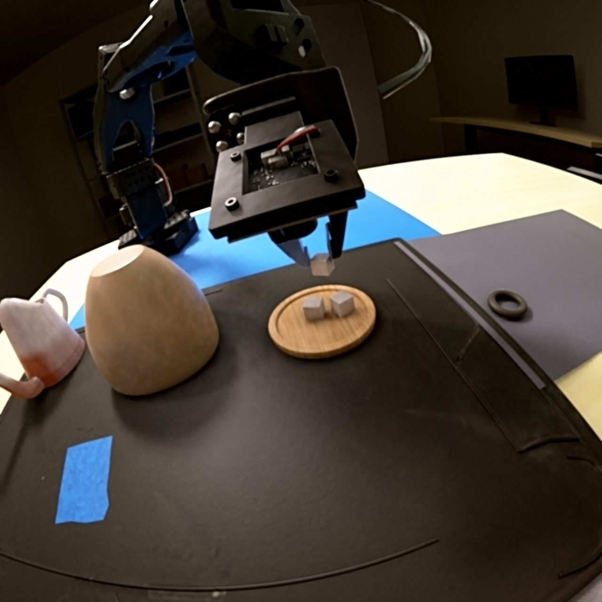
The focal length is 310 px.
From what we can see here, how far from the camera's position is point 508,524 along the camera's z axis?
6.6 centimetres

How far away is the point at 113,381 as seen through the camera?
146 mm

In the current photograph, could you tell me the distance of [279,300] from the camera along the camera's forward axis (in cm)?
20.5

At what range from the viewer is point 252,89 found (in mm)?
107

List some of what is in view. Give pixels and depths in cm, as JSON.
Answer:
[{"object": "white cube", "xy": [311, 306], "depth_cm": 16.7}, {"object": "dark ring", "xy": [520, 300], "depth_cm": 14.7}, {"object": "beige rounded container", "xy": [151, 341], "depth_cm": 14.0}]

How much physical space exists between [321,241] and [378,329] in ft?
0.46

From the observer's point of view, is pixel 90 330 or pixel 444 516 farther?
pixel 90 330

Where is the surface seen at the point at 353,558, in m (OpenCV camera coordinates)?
(0.017, 0.082, 0.072)

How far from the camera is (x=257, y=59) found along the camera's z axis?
0.11m

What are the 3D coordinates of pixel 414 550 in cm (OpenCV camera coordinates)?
(3.6, 7.8, 6.9)

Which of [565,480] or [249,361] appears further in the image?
[249,361]

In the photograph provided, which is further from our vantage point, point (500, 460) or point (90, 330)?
point (90, 330)

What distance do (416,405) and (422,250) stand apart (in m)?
0.14

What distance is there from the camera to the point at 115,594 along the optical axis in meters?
0.06

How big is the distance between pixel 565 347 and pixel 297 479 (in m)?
0.14

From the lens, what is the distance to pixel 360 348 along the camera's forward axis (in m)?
0.15

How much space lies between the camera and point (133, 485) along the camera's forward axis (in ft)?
0.35

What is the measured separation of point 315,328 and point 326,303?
0.077 feet
